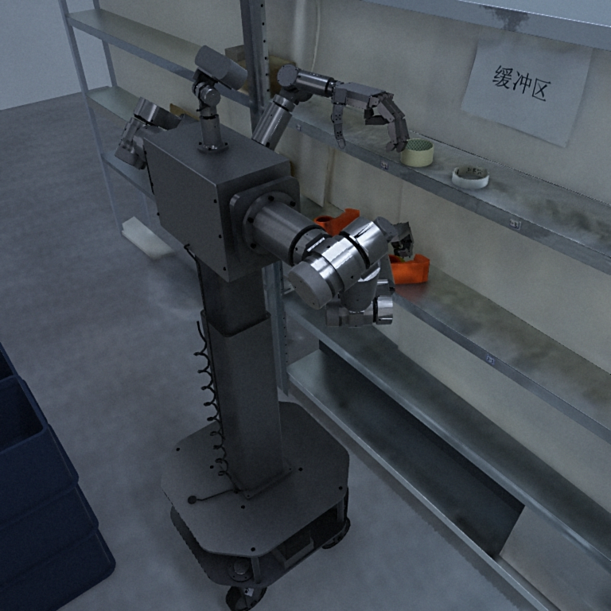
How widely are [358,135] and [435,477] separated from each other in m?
1.260

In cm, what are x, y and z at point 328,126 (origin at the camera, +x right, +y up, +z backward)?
(6.7, 53.0, -174.0)

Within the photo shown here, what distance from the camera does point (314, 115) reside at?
5.945 feet

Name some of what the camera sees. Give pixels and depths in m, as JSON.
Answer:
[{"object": "empty tape roll", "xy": [457, 172], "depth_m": 1.441}]

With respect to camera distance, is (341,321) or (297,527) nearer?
(341,321)

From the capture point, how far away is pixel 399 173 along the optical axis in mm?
1527

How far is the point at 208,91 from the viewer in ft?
3.717

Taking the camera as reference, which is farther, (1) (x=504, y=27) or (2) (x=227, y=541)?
(2) (x=227, y=541)

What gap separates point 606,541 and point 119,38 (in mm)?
2672

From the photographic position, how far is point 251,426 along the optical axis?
65.37 inches

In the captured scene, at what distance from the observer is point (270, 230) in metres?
1.096

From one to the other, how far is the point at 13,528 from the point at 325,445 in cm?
96.7

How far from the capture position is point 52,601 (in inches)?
77.27

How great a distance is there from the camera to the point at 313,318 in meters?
2.288

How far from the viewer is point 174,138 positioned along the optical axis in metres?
1.285

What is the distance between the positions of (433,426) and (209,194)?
112.3cm

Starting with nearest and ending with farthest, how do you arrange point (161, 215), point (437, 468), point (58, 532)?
point (161, 215)
point (58, 532)
point (437, 468)

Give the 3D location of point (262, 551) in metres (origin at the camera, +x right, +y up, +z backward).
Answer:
(-0.123, -0.698, -1.670)
